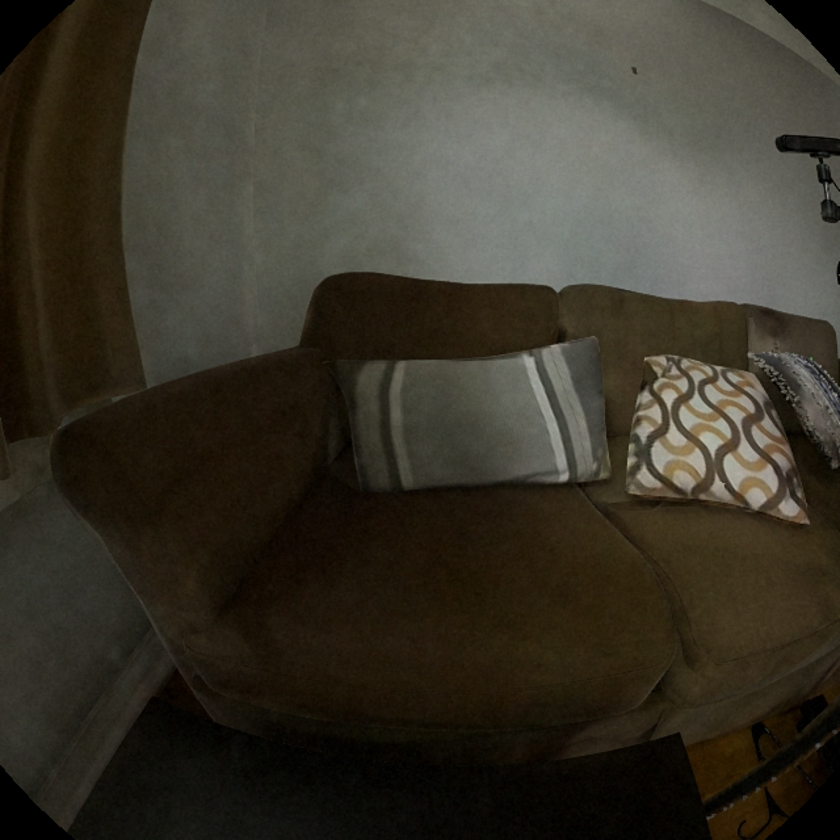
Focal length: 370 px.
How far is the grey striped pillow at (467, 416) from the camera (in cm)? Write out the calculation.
True size ~ 28.2 cm
Opposite edges: (462, 358), (474, 486)
Size in pixels = sqrt((474 - 462)**2 + (486 - 358)**2) = 129 px
Distance = focal length * true size / size in pixels = 370 * 28.2 / 129 = 80.9 cm
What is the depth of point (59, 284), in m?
0.352
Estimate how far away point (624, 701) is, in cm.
31.4
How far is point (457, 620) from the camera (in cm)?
40.6
